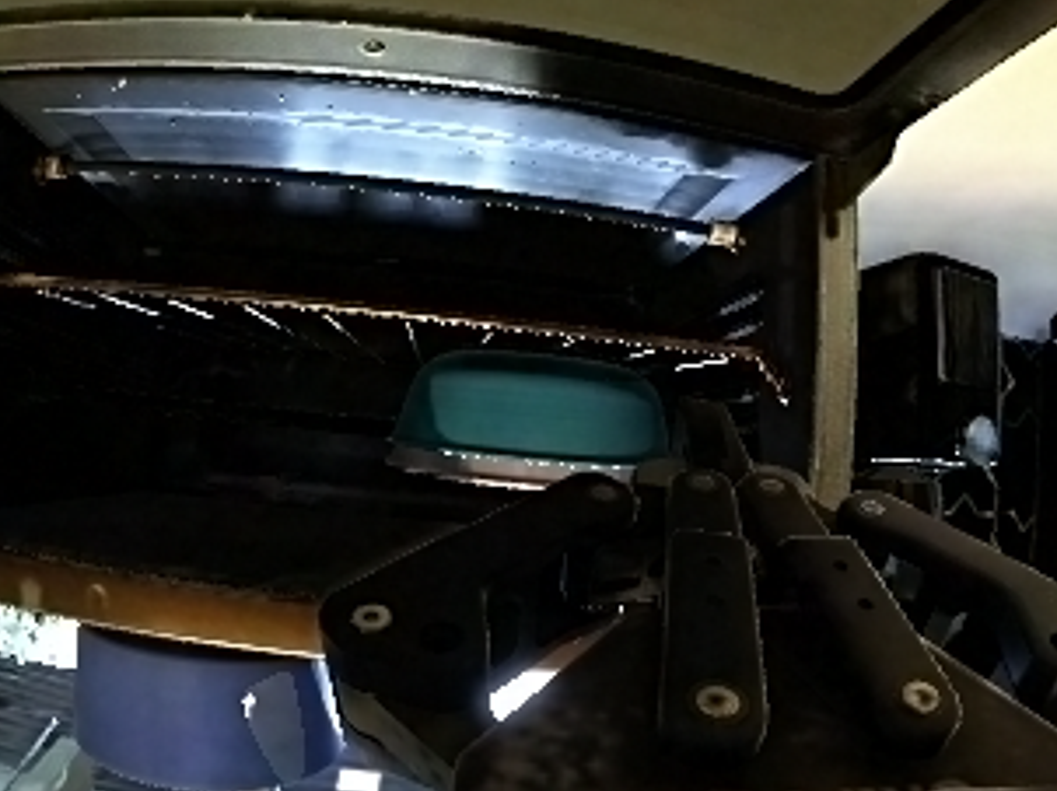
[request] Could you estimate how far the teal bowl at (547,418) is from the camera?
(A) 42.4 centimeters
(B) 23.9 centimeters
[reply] B
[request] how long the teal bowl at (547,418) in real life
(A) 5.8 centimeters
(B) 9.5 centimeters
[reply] B
